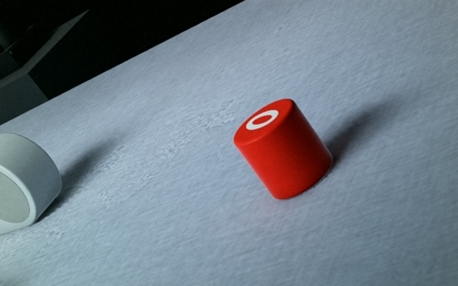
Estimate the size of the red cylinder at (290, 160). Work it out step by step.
True size ≈ 3.8 cm
Edge pixels: (256, 111), (310, 188)
Apparent size = √((310 − 256)² + (188 − 111)²) = 94 px
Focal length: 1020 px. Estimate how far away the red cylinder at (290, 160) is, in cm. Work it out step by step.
Depth = focal length × true size ÷ apparent size = 1020 × 3.8 ÷ 94 = 41.2 cm
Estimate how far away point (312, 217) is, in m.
0.368
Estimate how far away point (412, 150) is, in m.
0.364
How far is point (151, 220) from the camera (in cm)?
46.4
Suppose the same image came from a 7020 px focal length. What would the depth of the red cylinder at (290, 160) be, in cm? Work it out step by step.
Depth = focal length × true size ÷ apparent size = 7020 × 3.8 ÷ 94 = 283.8 cm
